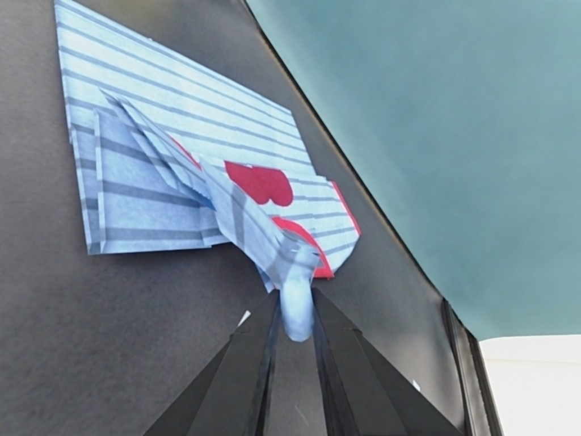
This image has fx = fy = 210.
In camera coordinates, the spot at column 120, row 418 has a depth of 10.8 cm.
Comparing how far the spot at column 59, row 251 and the spot at column 340, row 318 are from the camera, the farther is the spot at column 59, row 251.
Of the two, the spot at column 28, row 92 and the spot at column 543, row 276, the one nearest the camera is the spot at column 28, row 92.
